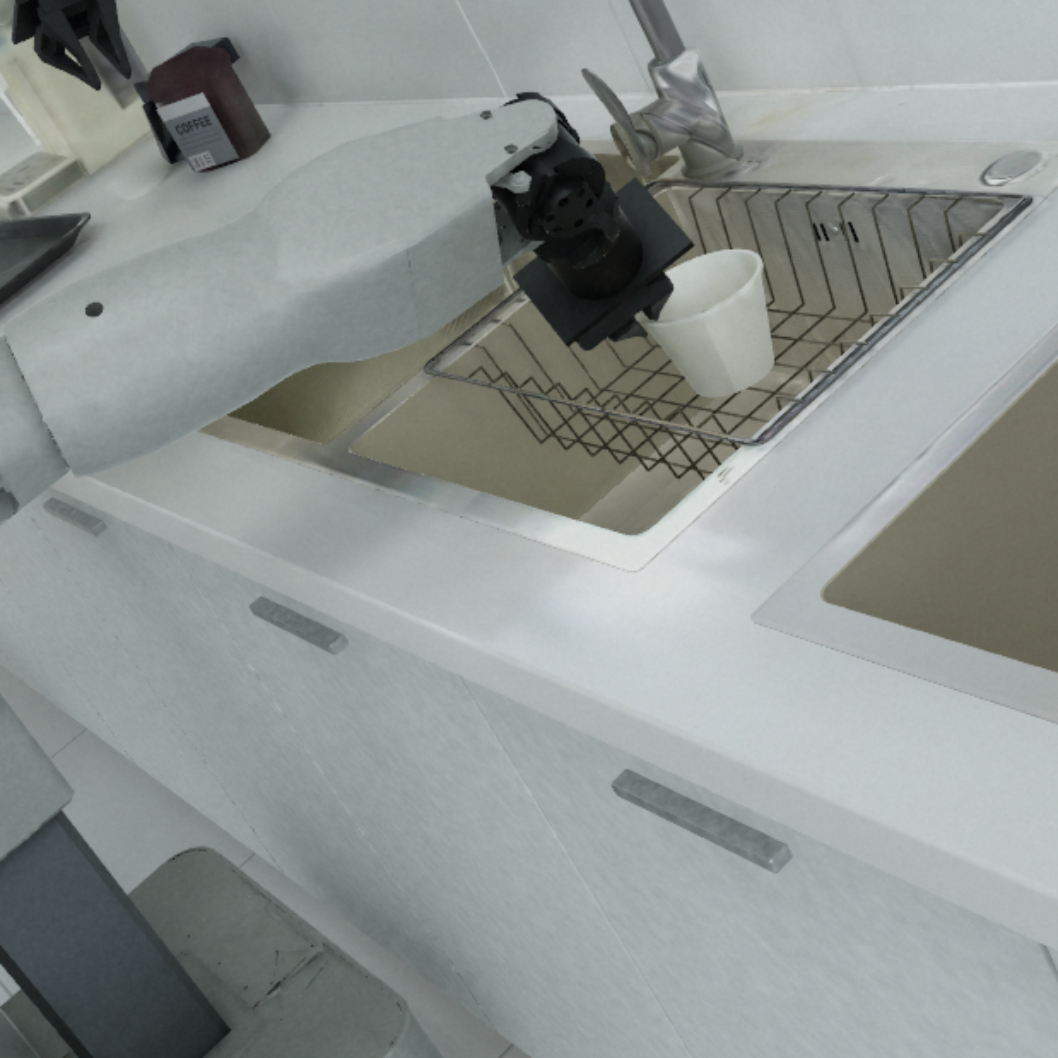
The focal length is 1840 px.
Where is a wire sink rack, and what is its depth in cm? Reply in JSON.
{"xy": [800, 405], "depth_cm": 104.7}
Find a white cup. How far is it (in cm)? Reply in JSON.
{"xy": [727, 327], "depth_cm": 122.1}
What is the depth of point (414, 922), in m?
1.75
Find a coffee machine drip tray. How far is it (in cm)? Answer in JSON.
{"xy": [57, 171], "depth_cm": 236.7}
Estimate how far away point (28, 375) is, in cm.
98.9
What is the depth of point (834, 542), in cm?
93.1
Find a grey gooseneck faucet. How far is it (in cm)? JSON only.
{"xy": [679, 108], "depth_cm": 137.3}
